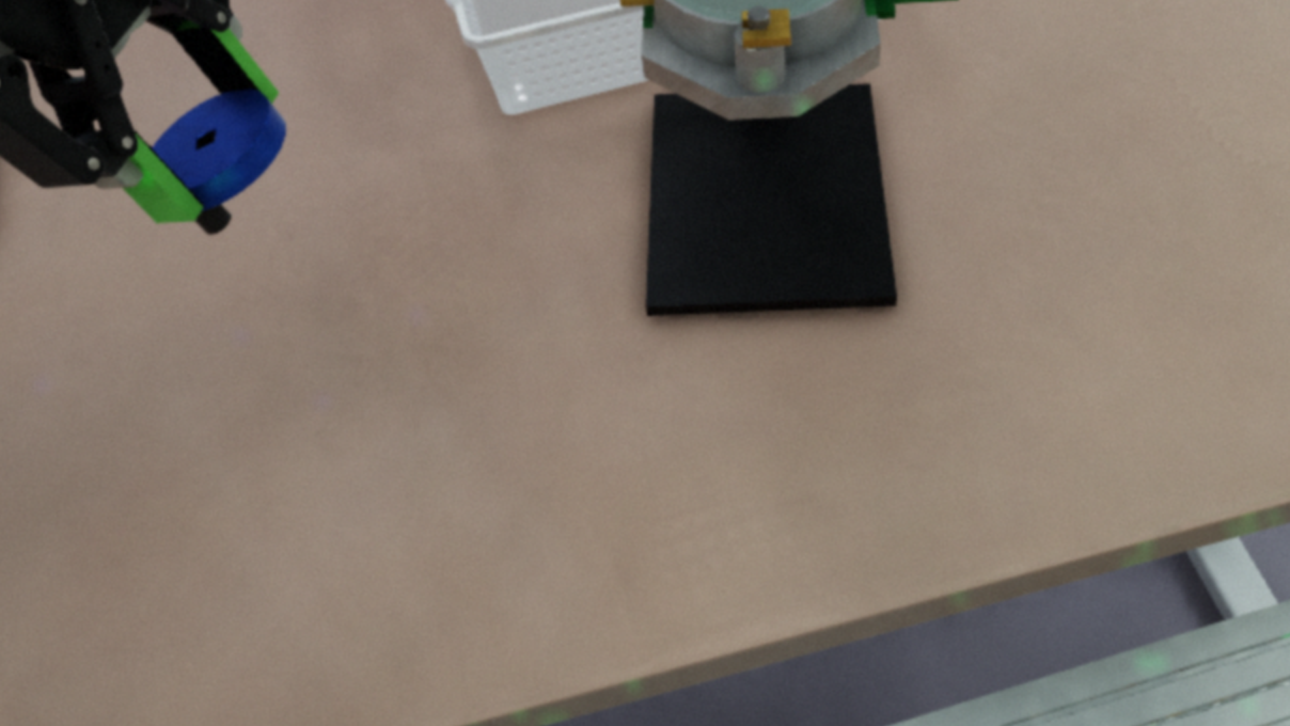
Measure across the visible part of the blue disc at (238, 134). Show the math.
True size ≈ 5.0 cm
Opposite edges: (188, 186), (270, 103)
Size in the image = √((270 - 188)² + (186 - 103)²) = 117 px
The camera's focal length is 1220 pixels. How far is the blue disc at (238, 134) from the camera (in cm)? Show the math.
Distance = focal length × true size / size in the image = 1220 × 5.0 / 117 = 52.1 cm
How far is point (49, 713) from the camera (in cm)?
57.0
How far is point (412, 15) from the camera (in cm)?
88.2
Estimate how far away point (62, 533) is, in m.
0.631
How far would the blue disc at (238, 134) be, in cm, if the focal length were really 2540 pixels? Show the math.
Distance = focal length × true size / size in the image = 2540 × 5.0 / 117 = 108.5 cm
